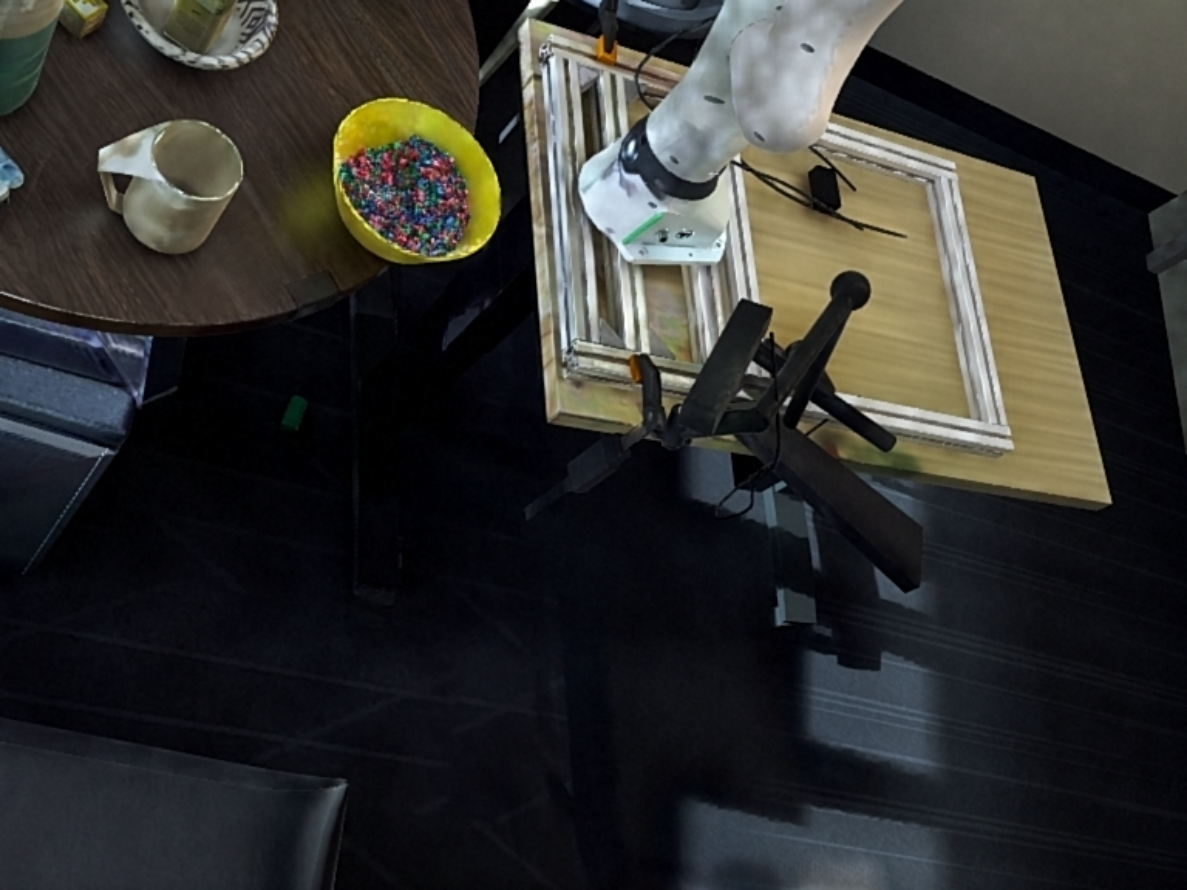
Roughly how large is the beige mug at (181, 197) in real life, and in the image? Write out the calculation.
Physical span ≈ 11.5 cm
Opposite edges: (151, 126), (201, 243)
Span in pixels = √((201 - 151)² + (243 - 126)²) = 127 px
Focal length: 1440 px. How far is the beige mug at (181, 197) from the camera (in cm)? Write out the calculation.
Depth = focal length × physical span / span in pixels = 1440 × 11.5 / 127 = 130.4 cm
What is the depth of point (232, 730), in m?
2.201
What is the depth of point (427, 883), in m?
2.274
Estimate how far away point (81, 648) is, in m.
2.128
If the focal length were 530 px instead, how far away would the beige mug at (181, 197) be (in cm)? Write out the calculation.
Depth = focal length × physical span / span in pixels = 530 × 11.5 / 127 = 48.0 cm
